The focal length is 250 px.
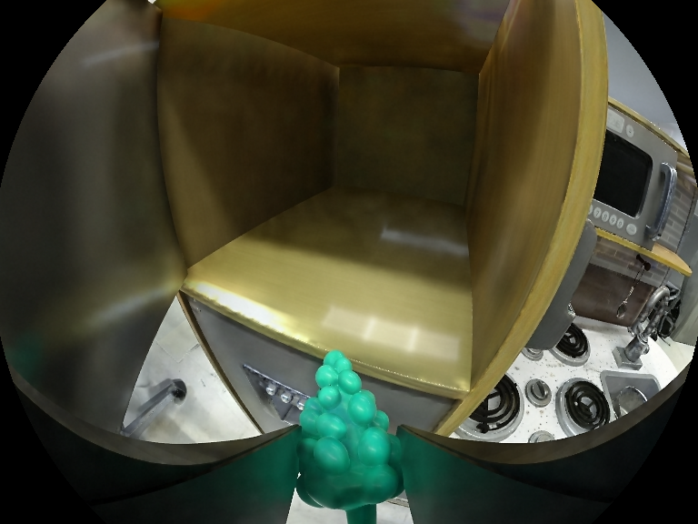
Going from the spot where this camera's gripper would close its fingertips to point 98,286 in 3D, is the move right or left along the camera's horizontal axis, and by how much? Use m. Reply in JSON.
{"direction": "left", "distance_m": 0.131}

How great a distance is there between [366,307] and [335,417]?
0.353 ft

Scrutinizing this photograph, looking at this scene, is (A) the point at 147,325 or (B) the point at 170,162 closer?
(A) the point at 147,325

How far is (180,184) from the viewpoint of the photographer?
0.592 feet

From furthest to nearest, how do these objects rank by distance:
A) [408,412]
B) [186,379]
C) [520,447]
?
1. [186,379]
2. [408,412]
3. [520,447]

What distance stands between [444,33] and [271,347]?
0.35m

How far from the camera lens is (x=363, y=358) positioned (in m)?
0.14

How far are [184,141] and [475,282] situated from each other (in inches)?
11.25

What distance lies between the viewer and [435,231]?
30.3cm

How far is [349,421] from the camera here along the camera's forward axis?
3.05 inches

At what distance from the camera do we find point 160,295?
0.15 m

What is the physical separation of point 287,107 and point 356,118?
0.565ft

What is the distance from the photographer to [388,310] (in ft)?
0.57

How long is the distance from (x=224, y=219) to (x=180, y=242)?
62mm

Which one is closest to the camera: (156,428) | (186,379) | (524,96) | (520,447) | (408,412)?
(520,447)

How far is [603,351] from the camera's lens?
0.30 meters

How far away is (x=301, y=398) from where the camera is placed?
0.21 meters

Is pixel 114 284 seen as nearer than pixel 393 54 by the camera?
Yes

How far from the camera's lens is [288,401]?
20.6 centimetres

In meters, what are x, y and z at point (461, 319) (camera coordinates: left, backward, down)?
(-0.083, -0.166, 0.043)

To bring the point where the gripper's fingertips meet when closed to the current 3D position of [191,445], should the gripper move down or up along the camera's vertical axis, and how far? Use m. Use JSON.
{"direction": "up", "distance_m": 0.033}

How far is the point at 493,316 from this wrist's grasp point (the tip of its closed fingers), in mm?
97

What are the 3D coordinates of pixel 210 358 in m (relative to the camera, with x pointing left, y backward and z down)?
(0.176, -0.261, 0.123)

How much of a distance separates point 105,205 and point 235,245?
17.0 cm

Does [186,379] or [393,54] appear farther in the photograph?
[186,379]

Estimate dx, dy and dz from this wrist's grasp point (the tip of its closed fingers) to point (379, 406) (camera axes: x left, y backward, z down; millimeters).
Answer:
(-24, -85, 42)

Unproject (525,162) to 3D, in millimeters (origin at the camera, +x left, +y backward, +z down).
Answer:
(-93, -99, -52)
